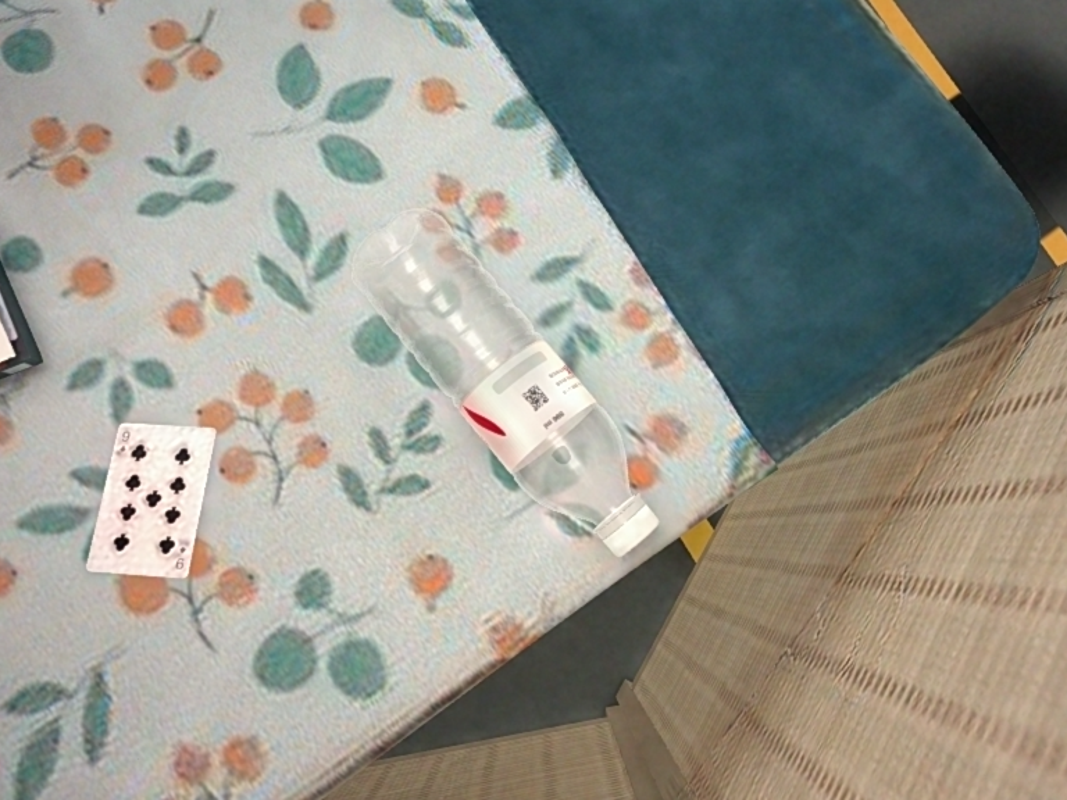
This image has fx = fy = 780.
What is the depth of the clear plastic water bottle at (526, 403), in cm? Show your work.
Actual size ≈ 20.6 cm
Opposite edges: (382, 229), (624, 523)
Size in pixels = √((624 − 382)² + (523 − 229)²) = 381 px
Distance = focal length × actual size ÷ size in pixels = 780 × 20.6 ÷ 381 = 42.2 cm
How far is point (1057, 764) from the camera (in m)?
0.307
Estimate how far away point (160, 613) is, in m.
0.436
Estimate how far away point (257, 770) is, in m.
0.424
